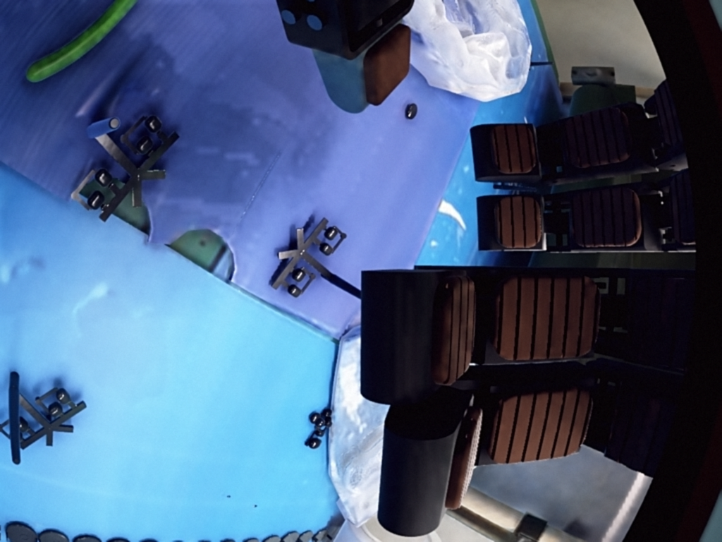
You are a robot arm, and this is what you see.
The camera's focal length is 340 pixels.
Need the farther of pixel (196, 99) and the black plastic sprue seen at (297, 273) from the camera.
Answer:
the black plastic sprue seen at (297, 273)
Need the farther of pixel (366, 142) and pixel (623, 243) from the camera.
Answer:
pixel (366, 142)
Need the farther of pixel (374, 67) and pixel (251, 37) from the camera.
Answer:
pixel (251, 37)
Need the farther of pixel (221, 327) and pixel (259, 529) from the camera.
Answer:
pixel (259, 529)
Between pixel (366, 142) and the black plastic sprue seen at (297, 273), how far is it, in cm?
Answer:
approximately 9.7 centimetres
